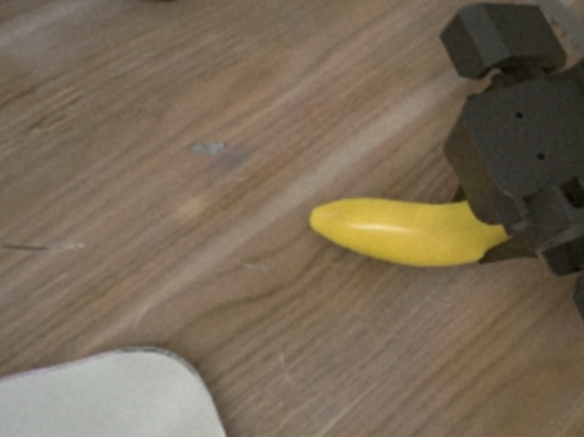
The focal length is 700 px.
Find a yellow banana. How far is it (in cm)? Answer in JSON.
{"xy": [444, 229], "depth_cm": 38.3}
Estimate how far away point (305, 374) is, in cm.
36.7
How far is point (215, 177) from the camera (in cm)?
39.9
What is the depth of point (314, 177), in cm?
41.5
